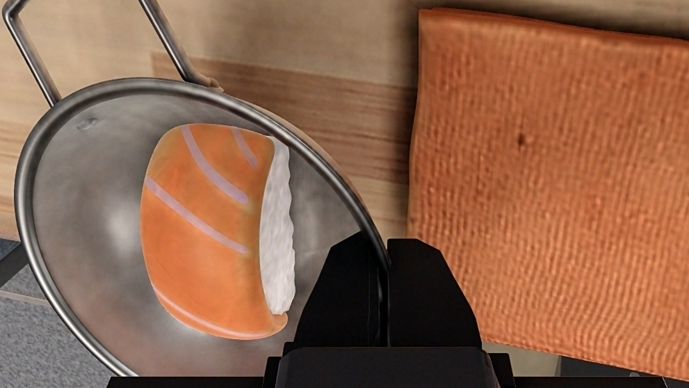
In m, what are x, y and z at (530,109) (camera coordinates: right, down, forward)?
(0.046, -0.021, 0.183)

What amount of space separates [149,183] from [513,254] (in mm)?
100

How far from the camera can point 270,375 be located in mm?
132

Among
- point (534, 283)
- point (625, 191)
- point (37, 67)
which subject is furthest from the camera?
point (534, 283)

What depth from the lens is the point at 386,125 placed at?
0.208m

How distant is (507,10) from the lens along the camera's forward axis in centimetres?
18.3

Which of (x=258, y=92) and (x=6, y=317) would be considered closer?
(x=258, y=92)

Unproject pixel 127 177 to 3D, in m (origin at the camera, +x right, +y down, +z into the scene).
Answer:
(-0.056, -0.004, 0.193)

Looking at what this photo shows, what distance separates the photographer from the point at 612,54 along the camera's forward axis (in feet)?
0.557

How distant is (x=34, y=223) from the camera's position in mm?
182

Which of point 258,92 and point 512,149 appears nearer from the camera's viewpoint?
point 512,149

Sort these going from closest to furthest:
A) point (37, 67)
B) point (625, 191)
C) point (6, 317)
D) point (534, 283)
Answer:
point (37, 67) < point (625, 191) < point (534, 283) < point (6, 317)

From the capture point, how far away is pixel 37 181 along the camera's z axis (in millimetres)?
176

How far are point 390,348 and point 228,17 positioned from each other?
0.135 metres

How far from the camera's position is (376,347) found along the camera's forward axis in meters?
0.097

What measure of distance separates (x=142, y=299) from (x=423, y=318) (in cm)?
10.0

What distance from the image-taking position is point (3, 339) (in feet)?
4.271

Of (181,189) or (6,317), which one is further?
(6,317)

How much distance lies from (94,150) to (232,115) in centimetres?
3.6

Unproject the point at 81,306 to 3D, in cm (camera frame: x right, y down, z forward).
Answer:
(-6.8, 2.9, 19.6)

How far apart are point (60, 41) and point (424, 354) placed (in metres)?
0.175

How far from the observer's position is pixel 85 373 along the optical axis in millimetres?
1285

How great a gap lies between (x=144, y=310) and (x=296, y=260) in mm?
45
